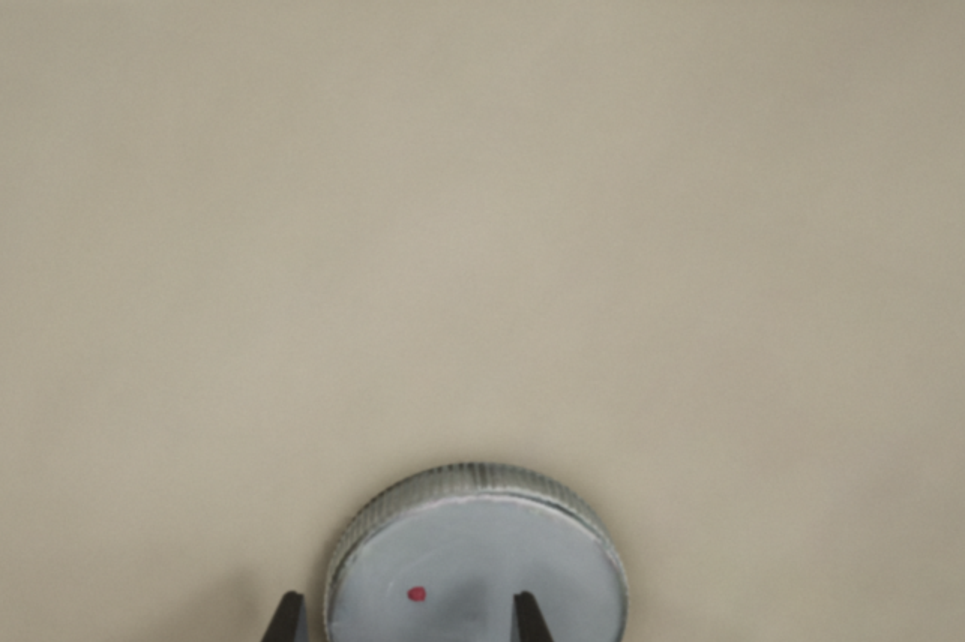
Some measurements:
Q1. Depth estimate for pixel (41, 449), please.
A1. 6 inches

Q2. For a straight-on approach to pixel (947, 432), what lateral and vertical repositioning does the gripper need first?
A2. right by 4 inches; up by 1 inch

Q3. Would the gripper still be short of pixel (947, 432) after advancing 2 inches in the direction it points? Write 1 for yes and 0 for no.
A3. 0

